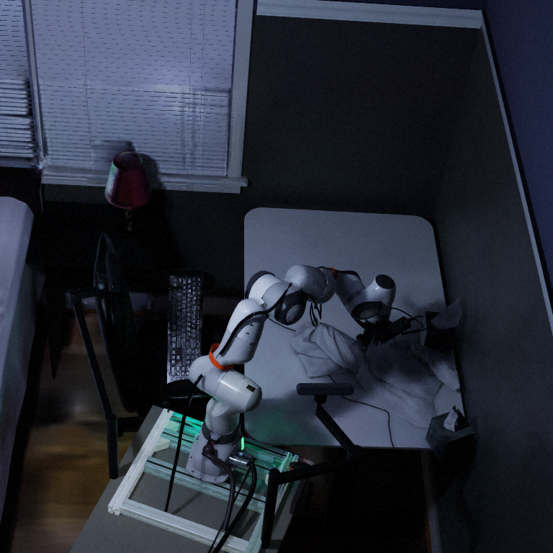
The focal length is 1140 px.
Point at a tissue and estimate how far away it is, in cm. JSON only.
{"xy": [445, 318], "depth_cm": 422.9}
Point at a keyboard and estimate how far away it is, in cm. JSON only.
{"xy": [181, 306], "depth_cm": 449.8}
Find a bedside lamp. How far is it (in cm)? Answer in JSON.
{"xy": [124, 173], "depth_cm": 442.9}
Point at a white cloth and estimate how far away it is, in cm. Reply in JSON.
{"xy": [331, 345], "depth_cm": 420.1}
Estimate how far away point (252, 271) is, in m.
4.516
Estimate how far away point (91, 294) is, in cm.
393.6
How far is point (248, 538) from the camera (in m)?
3.683
